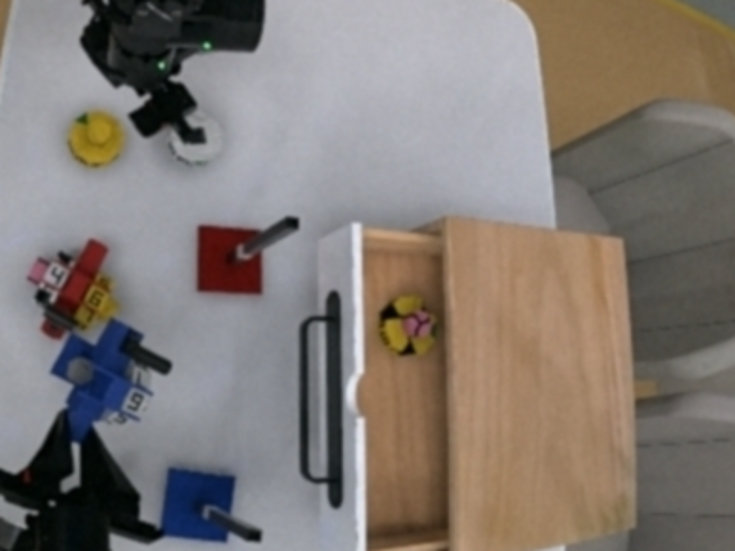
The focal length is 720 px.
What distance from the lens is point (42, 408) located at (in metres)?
0.680

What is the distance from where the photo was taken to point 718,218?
4.259 feet

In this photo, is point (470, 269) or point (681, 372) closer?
point (470, 269)

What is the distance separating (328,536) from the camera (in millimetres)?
672

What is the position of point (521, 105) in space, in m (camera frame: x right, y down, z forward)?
(0.241, -0.262, 1.072)

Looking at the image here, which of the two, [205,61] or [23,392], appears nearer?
[23,392]

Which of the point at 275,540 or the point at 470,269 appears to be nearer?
the point at 470,269

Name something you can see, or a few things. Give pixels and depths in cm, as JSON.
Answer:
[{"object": "blue stand", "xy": [190, 491], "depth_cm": 73.3}, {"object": "wooden drawer cabinet", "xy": [413, 459], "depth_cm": 73.8}, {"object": "red stand", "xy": [232, 247], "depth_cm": 80.2}, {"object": "yellow wheel", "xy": [93, 144], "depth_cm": 72.3}]

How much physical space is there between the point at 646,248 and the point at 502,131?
58.6 centimetres

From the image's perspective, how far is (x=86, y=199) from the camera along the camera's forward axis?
73.7cm

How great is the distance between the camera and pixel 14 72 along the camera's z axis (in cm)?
71.5

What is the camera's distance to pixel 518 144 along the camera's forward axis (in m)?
1.052

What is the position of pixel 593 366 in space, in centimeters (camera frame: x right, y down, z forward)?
(25.3, 10.2, 77.1)

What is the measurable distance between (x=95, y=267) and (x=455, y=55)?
2.027 feet

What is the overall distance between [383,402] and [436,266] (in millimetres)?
164

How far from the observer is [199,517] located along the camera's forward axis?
0.732 meters

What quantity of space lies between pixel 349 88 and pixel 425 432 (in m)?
0.458

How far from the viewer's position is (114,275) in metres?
0.740
